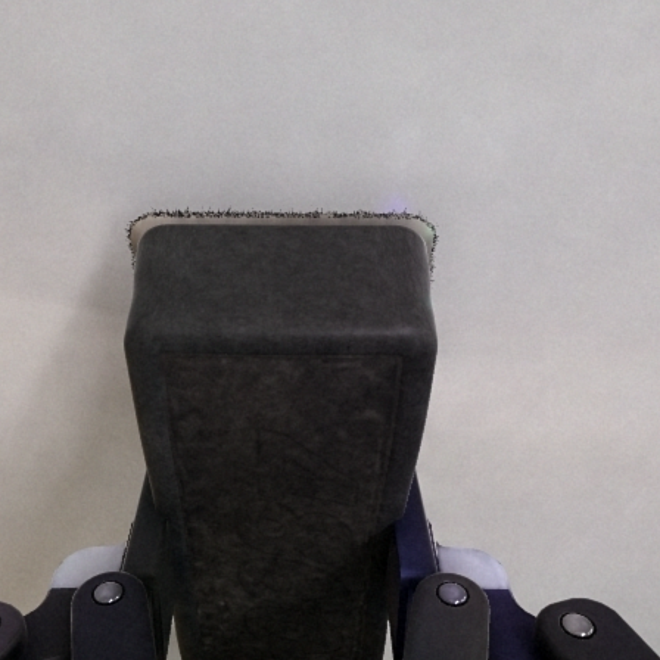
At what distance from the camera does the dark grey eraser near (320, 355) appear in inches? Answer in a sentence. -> The dark grey eraser near (320, 355) sits 4.7 inches from the camera.
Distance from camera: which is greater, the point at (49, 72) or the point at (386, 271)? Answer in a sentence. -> Between the point at (49, 72) and the point at (386, 271), the more distant from the lens is the point at (49, 72).
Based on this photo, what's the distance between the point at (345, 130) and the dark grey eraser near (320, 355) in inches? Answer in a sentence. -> The vector from the point at (345, 130) to the dark grey eraser near (320, 355) has a length of 2.7 inches.
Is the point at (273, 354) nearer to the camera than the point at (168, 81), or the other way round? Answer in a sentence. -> Depth-wise, of the point at (168, 81) and the point at (273, 354), the nearer is the point at (273, 354).
